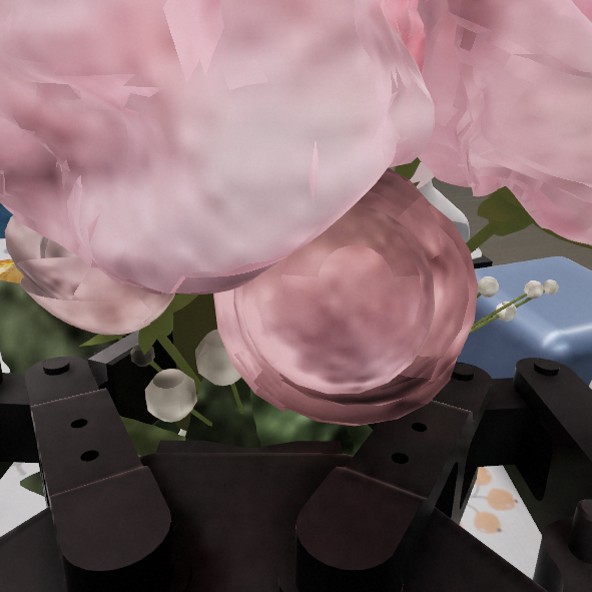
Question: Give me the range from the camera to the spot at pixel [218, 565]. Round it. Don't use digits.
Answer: seven centimetres

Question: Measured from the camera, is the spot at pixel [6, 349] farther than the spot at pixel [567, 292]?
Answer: nope

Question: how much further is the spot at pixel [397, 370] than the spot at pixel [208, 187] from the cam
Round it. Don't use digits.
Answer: five centimetres

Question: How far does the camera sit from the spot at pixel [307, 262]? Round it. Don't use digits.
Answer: seven centimetres

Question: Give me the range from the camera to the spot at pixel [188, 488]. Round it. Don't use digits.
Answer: eight centimetres

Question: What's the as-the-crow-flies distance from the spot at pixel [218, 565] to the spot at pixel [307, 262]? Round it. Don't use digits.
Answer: four centimetres

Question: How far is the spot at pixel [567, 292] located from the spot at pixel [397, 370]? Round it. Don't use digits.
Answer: sixty-eight centimetres

